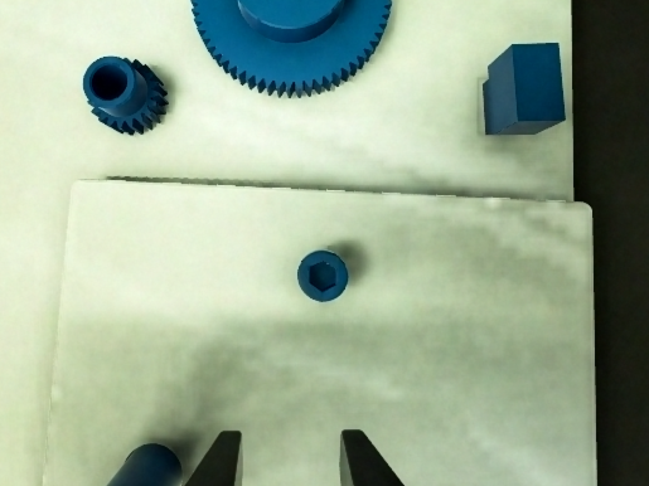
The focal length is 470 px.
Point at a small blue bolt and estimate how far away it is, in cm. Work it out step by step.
Position in the image: (324, 280)
Edge pixels: (322, 249), (322, 302)
Apparent size = 302 - 249 = 53 px
Actual size ≈ 1.3 cm
Distance = focal length * actual size / apparent size = 470 * 1.3 / 53 = 11.5 cm
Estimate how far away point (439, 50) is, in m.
0.15
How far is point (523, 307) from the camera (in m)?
0.13
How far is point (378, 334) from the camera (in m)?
0.13
